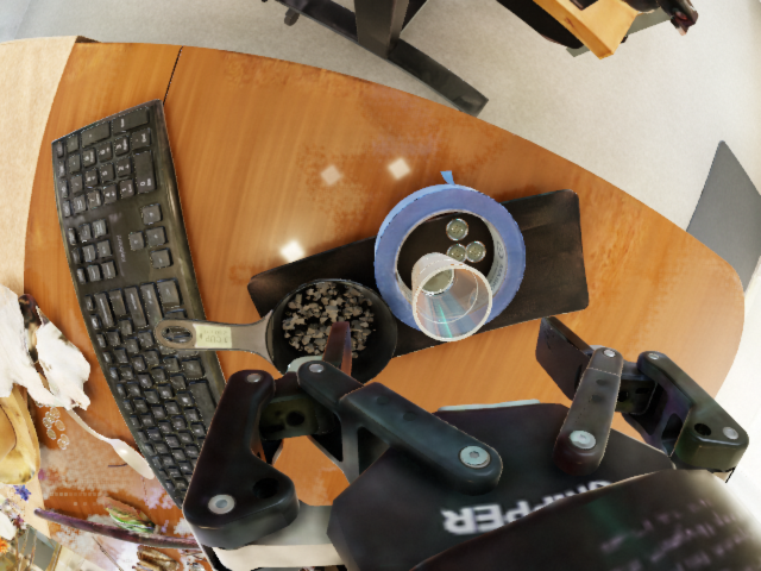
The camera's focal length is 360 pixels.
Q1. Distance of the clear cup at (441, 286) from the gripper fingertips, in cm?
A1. Distance is 11.2 centimetres.

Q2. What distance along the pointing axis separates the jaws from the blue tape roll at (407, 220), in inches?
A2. Approximately 3.1 inches.

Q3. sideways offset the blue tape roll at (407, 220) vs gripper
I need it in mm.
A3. 10 millimetres left to line up with the blue tape roll at (407, 220).

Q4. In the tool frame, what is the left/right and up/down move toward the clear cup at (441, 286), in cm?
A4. The alignment correction needed for the clear cup at (441, 286) in the end effector's frame is 2.0 centimetres right and 1.4 centimetres down.

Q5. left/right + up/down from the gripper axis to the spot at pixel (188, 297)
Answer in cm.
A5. In the gripper's frame, pointing the fingers straight at the spot at pixel (188, 297) calls for a shift of 19.0 centimetres left and 2.5 centimetres down.

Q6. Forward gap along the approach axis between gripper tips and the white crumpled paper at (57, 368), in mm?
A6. 92 millimetres in the pointing direction.

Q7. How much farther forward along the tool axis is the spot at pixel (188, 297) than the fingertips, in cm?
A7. The spot at pixel (188, 297) is 11.4 centimetres ahead.

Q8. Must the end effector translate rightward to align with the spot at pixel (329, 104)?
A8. No

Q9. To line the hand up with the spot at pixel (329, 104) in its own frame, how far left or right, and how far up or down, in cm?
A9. Aligning the claw with the spot at pixel (329, 104) in the tool frame takes 6.5 centimetres left and 12.5 centimetres up.

